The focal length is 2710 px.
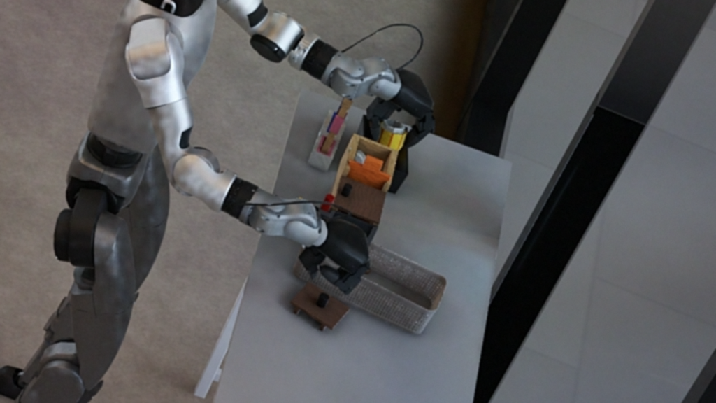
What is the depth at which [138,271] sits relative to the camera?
4740mm

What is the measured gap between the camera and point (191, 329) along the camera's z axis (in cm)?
532.1

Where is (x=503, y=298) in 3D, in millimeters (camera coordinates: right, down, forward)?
(251, 167, 4658)

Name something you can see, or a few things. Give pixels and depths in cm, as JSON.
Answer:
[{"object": "cover", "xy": [315, 300], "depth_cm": 432.0}]

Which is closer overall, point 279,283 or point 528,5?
point 279,283

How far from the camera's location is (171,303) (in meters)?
5.355

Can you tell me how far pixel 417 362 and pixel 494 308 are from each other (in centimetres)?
38.3

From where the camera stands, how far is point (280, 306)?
430.6 centimetres

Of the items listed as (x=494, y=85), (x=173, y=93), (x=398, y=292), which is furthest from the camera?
(x=494, y=85)

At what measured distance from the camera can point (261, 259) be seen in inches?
172.18

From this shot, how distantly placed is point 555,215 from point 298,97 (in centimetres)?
51.9

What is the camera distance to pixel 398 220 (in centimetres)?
457.6

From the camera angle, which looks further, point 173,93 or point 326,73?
point 326,73

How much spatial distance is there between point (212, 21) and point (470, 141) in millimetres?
1728

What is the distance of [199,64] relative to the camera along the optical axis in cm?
427.3

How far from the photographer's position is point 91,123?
4350 mm

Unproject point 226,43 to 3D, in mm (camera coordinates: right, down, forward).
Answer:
(-294, -352, 6053)

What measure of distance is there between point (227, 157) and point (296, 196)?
1249 millimetres
